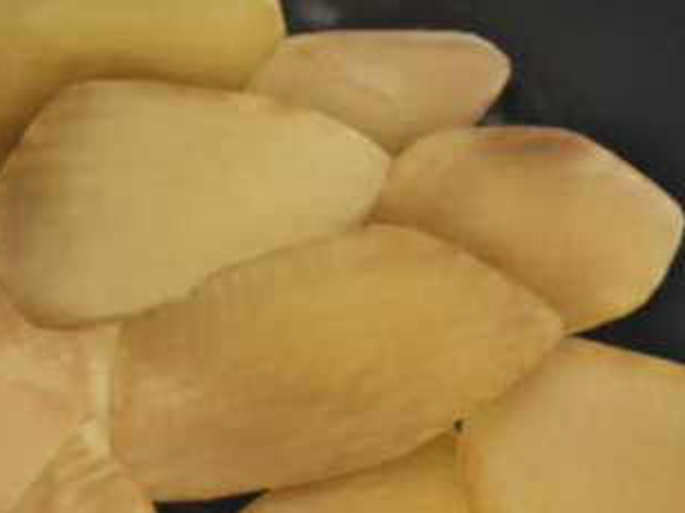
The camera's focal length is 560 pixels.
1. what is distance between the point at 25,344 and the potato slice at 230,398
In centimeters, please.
2.8
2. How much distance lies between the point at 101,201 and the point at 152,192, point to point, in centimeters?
0.6
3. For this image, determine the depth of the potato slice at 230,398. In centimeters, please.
7.5
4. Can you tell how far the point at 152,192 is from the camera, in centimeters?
7.9
